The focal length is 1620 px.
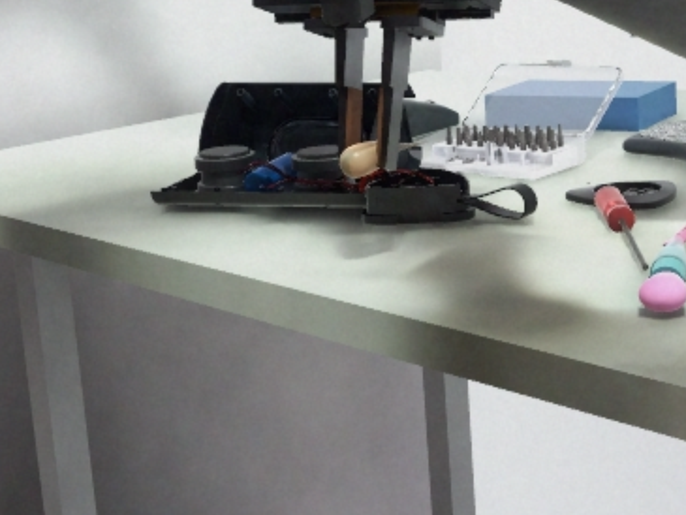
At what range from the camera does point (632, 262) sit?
0.922 m

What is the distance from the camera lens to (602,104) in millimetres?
1217

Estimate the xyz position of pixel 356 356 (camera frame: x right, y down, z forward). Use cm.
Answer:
(1.4, 10.8, 178.4)

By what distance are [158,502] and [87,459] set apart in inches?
6.72

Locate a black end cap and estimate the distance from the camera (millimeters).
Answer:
(448, 205), 1052 millimeters

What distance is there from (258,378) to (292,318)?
78.2cm

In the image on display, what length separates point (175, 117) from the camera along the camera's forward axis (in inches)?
62.29

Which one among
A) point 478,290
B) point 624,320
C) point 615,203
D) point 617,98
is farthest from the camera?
point 617,98

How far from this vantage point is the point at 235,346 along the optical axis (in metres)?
1.677

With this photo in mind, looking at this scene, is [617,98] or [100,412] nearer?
[617,98]

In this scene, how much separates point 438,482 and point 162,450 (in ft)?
1.142

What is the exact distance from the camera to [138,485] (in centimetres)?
162.8

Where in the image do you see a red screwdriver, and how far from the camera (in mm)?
(609, 198), 1016 mm

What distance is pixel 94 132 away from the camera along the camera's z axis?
1528mm

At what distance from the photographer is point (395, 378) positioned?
182.7cm

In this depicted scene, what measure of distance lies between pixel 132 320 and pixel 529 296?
0.784 m

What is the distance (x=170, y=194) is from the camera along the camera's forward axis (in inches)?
44.87

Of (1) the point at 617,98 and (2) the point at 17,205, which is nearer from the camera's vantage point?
(2) the point at 17,205

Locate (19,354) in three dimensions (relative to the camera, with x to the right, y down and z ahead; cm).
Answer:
(-30.2, 9.0, 151.8)
